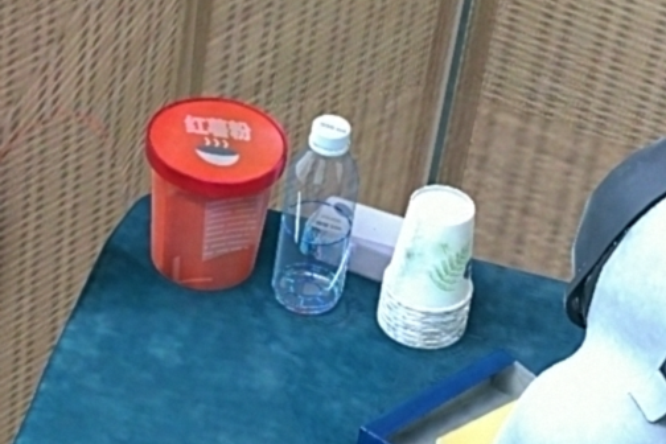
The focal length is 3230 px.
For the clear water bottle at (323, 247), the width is 0.2 feet.
